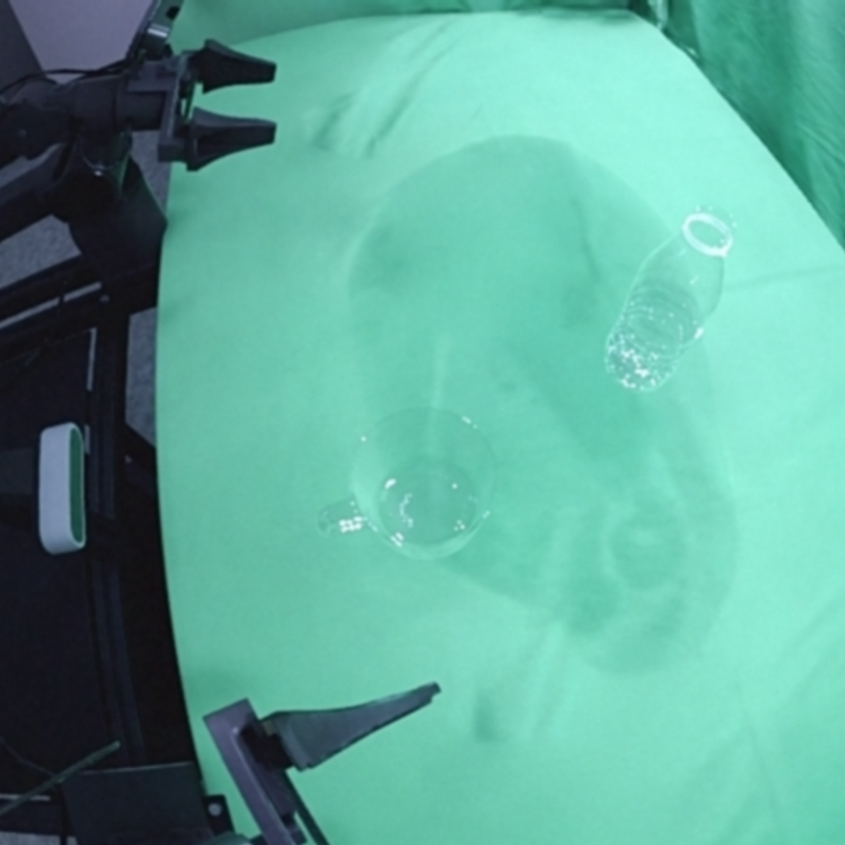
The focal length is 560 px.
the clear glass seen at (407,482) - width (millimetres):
89
